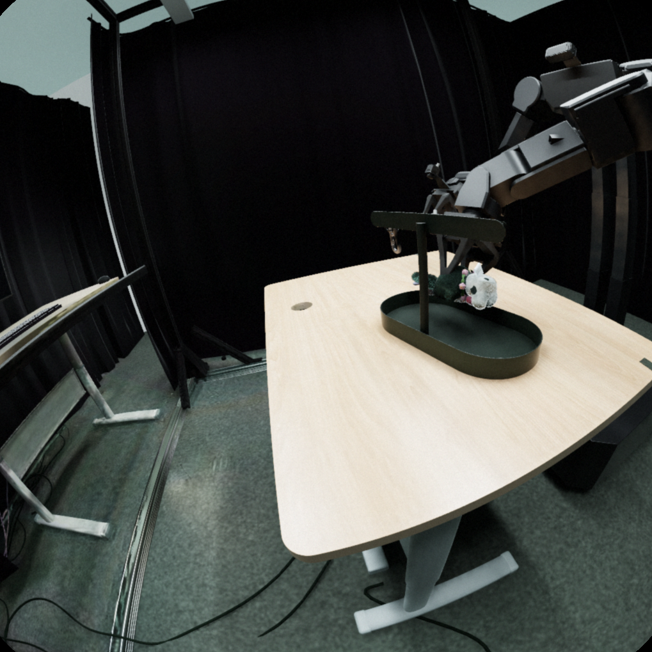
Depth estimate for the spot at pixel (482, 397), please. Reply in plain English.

Roughly 32.3 cm.

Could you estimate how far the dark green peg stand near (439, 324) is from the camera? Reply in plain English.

Roughly 50.1 cm from the viewpoint.

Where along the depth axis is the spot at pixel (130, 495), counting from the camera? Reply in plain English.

I'd estimate 95.5 cm.

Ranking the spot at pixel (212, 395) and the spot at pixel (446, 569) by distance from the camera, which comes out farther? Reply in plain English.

The spot at pixel (212, 395), I'd say.

